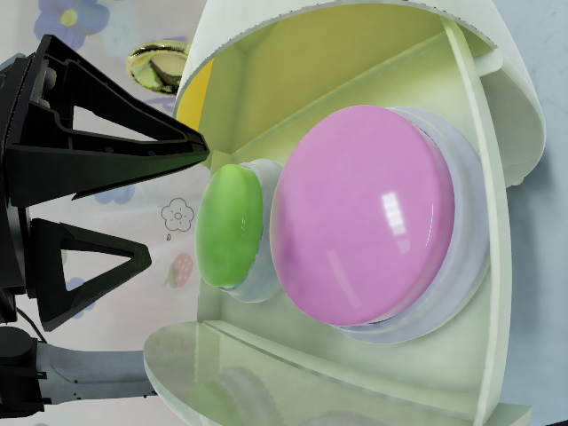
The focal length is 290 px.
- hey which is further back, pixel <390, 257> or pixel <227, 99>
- Pixel <227, 99>
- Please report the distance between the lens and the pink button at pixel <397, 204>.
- 2.6 in
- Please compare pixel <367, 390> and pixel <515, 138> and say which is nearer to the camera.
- Pixel <367, 390>
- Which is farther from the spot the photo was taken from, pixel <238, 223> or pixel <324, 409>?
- Pixel <238, 223>
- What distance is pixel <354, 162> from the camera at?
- 3.0 in
